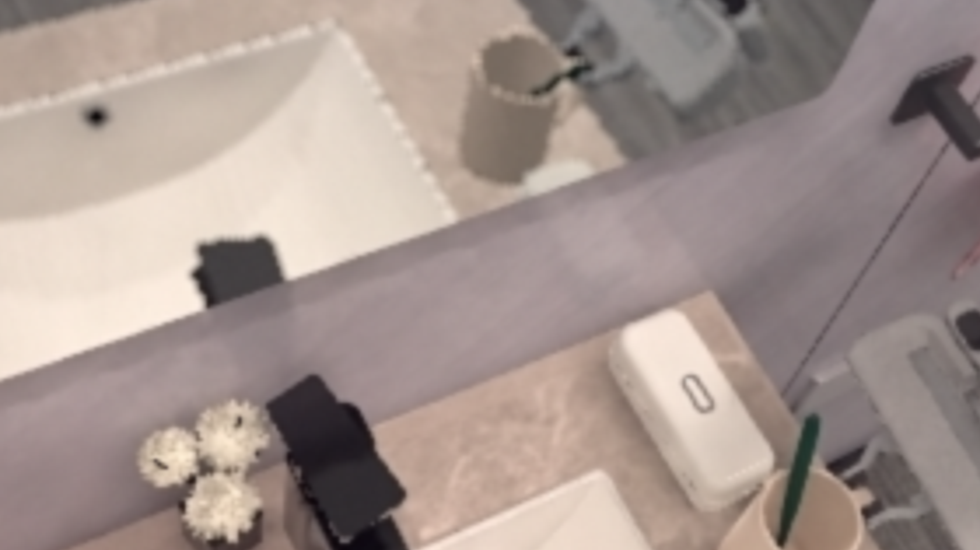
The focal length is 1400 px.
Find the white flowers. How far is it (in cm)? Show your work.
Position in the image: (215, 499)
Endpoints: (196, 429), (242, 532)
Apparent size = sqrt((242 - 196)^2 + (532 - 429)^2) = 113 px
Real size ≈ 7.2 cm
Distance from the camera = focal length * real size / apparent size = 1400 * 7.2 / 113 = 89.2 cm
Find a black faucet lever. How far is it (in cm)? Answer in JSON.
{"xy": [330, 453], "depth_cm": 85.8}
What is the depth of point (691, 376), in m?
1.072
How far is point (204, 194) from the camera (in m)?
0.673
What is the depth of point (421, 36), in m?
0.659
